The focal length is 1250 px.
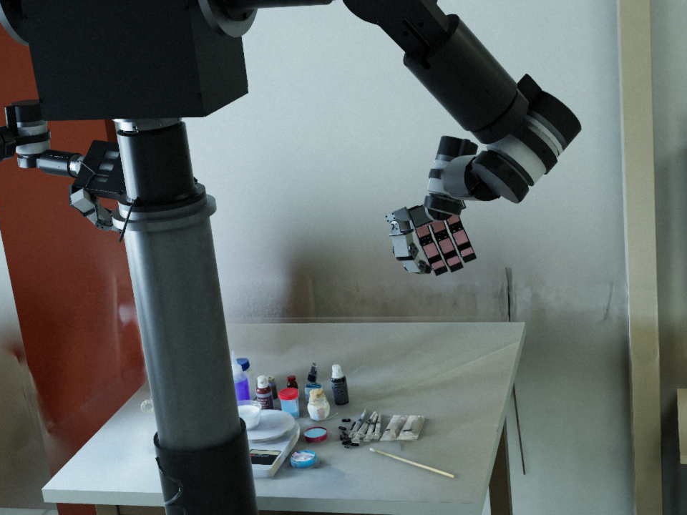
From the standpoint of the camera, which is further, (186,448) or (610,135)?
(610,135)

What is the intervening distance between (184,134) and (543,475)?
1889 mm

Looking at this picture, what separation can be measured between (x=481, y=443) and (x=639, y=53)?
107.5 cm

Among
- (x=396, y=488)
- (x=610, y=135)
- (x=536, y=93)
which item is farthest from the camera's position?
(x=610, y=135)

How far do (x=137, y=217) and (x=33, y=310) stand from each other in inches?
70.21

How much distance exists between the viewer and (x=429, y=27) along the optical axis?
1817mm

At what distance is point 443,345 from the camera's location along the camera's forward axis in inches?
120.56

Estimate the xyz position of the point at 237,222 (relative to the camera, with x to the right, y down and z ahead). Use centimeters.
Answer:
(-30.0, -9.8, 353.3)

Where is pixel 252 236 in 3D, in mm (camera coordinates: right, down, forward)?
(-258, -60, 3536)

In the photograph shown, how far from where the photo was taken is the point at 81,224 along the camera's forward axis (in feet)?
11.805

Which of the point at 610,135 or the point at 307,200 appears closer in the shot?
the point at 610,135

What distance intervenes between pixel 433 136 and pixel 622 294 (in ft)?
2.162

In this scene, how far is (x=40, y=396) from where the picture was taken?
3847 mm

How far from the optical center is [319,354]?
3094 millimetres

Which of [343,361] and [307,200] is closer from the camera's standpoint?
[343,361]

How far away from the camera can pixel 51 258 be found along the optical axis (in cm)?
366.5

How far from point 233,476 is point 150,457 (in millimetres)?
485

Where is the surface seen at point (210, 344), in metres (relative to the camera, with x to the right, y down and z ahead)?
(-0.229, 0.150, 2.160)

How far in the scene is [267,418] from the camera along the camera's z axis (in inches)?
106.18

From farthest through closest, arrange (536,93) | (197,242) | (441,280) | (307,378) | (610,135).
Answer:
(441,280) > (610,135) > (307,378) > (197,242) > (536,93)

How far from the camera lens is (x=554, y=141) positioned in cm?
191.5

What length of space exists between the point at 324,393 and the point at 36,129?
0.876 metres

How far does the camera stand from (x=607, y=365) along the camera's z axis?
133.66 inches
